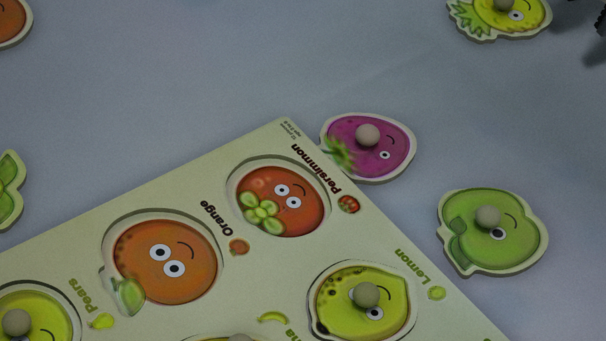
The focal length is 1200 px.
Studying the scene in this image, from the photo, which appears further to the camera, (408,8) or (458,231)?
(408,8)

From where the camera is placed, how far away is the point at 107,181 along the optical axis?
0.595 m

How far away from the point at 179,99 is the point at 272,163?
6.8 cm

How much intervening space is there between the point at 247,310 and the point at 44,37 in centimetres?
21.4

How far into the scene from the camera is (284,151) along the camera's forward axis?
0.610 meters

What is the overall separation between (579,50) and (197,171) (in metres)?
0.244

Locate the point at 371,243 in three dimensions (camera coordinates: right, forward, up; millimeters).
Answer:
(33, 575, -35)

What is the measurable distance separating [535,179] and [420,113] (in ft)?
0.235

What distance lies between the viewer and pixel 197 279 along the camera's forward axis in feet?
1.824

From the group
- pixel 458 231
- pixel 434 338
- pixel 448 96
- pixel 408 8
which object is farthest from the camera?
pixel 408 8

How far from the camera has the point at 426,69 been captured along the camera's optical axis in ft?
2.199

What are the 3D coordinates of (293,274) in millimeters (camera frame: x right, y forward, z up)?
(-4, 559, -48)

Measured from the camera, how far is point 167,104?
2.081 ft

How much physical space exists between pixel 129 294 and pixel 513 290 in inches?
7.14

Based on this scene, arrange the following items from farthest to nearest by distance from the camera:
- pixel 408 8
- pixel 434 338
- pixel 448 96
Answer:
pixel 408 8
pixel 448 96
pixel 434 338

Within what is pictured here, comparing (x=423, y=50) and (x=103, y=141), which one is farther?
(x=423, y=50)

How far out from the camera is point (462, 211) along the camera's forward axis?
1.960ft

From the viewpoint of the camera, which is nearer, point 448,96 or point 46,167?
point 46,167

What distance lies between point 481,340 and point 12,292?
8.34 inches

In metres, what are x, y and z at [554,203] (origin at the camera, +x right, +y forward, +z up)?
(0.128, 0.611, -0.017)

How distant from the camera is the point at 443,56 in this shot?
0.679 metres

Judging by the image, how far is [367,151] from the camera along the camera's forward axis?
2.032ft

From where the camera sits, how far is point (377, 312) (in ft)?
1.798
